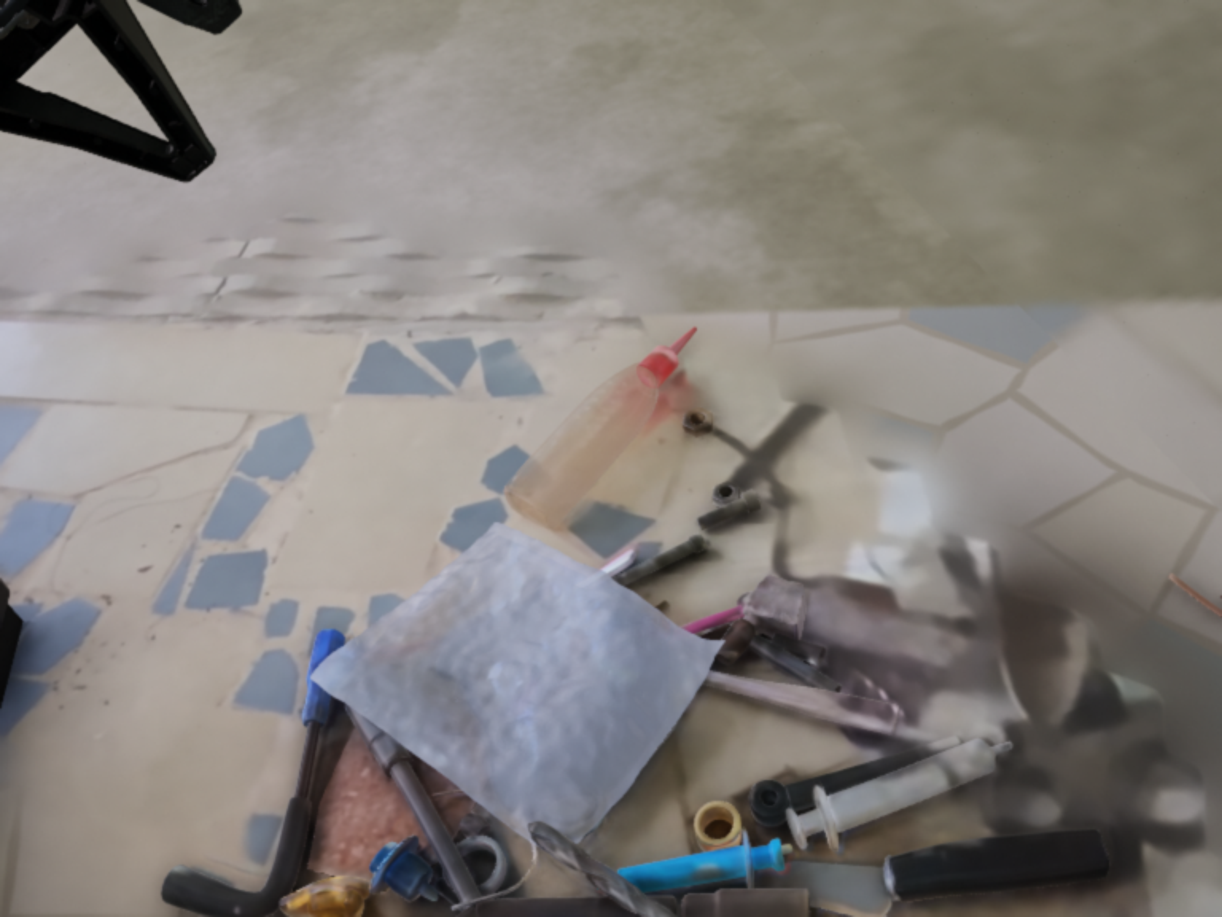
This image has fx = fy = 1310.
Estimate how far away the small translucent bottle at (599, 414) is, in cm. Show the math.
True span ≈ 3.6 cm
Edges: (583, 399), (630, 442)
Apparent span = √((630 − 583)² + (442 − 399)²) = 64 px
Distance = focal length × true span ÷ apparent span = 1310 × 3.6 ÷ 64 = 73.7 cm
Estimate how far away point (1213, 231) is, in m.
0.769
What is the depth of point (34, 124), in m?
0.390
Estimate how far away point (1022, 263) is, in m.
0.780
